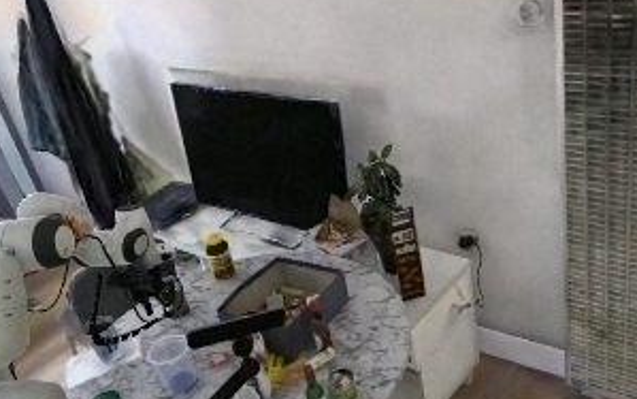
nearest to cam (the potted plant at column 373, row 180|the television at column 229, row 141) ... The potted plant.
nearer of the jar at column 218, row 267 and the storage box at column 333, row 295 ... The storage box.
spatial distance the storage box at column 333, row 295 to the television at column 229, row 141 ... 108 cm.
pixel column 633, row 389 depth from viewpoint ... 223 cm.
